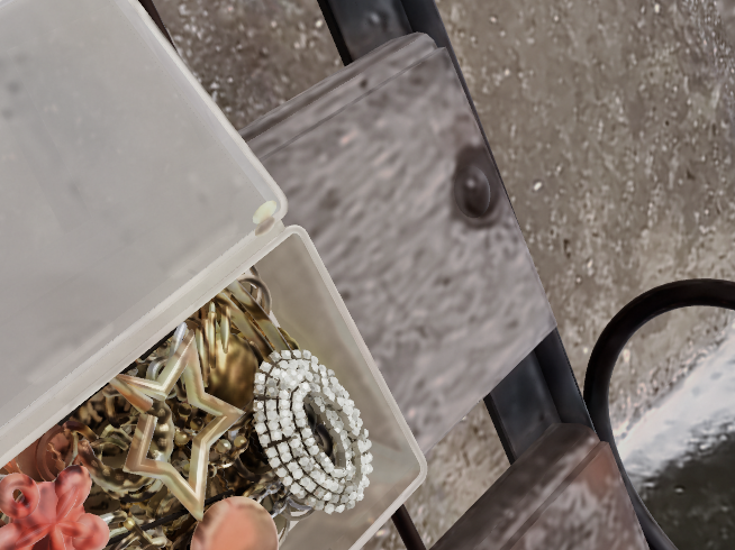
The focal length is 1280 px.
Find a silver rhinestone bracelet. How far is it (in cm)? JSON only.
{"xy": [272, 394], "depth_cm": 28.6}
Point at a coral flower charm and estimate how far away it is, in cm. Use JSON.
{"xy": [55, 523], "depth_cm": 24.8}
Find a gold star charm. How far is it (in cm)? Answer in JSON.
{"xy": [137, 458], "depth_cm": 26.7}
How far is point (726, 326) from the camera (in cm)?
129.3
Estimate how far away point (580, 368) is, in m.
1.144
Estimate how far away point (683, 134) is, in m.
1.260
